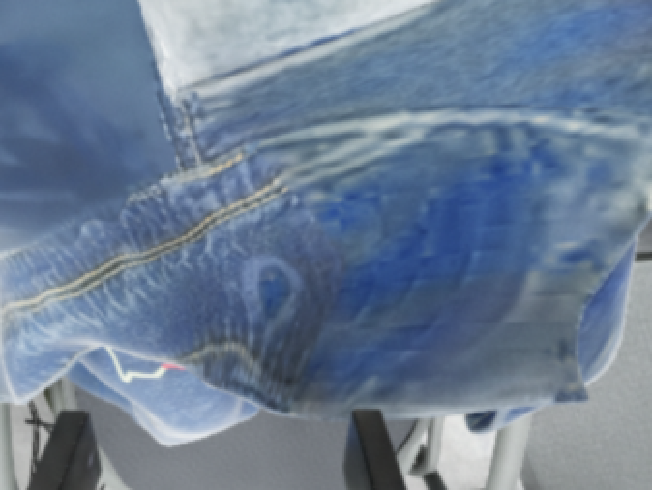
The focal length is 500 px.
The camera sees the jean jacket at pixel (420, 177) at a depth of 14.4 centimetres.
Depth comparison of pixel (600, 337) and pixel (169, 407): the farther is pixel (169, 407).
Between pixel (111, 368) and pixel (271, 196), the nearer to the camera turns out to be pixel (271, 196).
